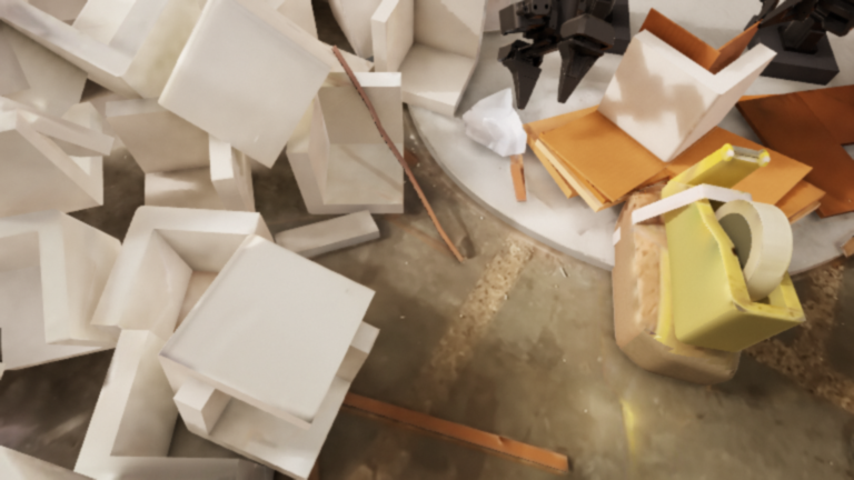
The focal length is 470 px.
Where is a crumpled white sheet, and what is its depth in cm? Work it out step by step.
Location: (486, 121)
Edge pixels: (466, 136), (520, 118)
Size in pixels = sqrt((520 - 466)^2 + (136 - 118)^2) = 57 px
True size: about 10.3 cm
Distance from the camera = focal length * true size / size in pixels = 470 * 10.3 / 57 = 84.9 cm
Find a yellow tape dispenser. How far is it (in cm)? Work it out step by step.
Location: (682, 277)
Edge pixels: (685, 170), (719, 383)
Size in pixels = sqrt((719 - 685)^2 + (383 - 170)^2) = 216 px
True size: about 28.4 cm
Distance from the camera = focal length * true size / size in pixels = 470 * 28.4 / 216 = 61.8 cm
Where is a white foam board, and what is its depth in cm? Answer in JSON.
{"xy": [688, 99], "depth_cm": 68.5}
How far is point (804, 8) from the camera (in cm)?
69.4
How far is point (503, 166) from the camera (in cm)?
81.3
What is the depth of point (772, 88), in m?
0.93
